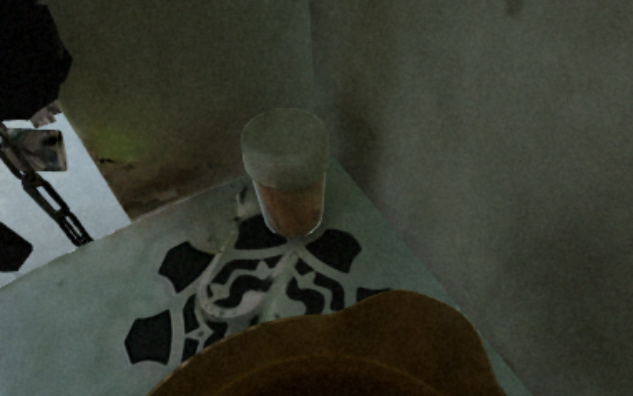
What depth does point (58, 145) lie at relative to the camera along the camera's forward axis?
35.5 centimetres

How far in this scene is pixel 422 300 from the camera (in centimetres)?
9.8

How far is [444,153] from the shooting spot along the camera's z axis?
21.8cm

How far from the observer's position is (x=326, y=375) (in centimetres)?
17.2

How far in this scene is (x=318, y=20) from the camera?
0.291 meters

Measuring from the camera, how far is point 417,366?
0.103m

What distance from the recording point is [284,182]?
24.5 cm

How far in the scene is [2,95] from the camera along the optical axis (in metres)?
0.191

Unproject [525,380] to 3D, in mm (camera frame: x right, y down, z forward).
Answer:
(117, 102, 217)

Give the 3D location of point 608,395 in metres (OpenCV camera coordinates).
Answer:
(0.127, 0.086, 0.167)

